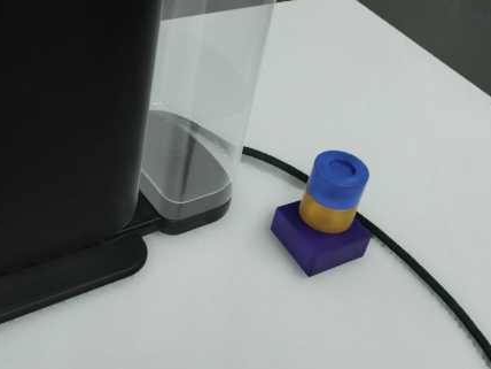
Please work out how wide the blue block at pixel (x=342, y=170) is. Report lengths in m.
0.039m
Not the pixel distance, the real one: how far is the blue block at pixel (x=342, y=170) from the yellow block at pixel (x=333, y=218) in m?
0.035m
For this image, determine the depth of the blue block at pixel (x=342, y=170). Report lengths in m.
0.501m
